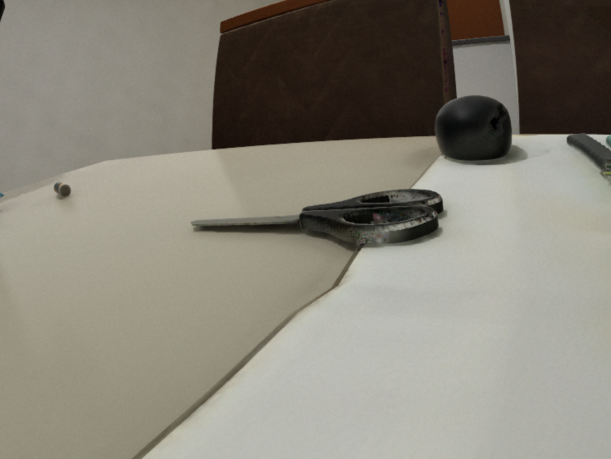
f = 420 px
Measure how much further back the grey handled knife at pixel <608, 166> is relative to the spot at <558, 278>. 8.2 centimetres.
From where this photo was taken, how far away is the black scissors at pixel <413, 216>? 16.2 centimetres.
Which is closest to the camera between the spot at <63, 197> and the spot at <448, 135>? The spot at <448, 135>.
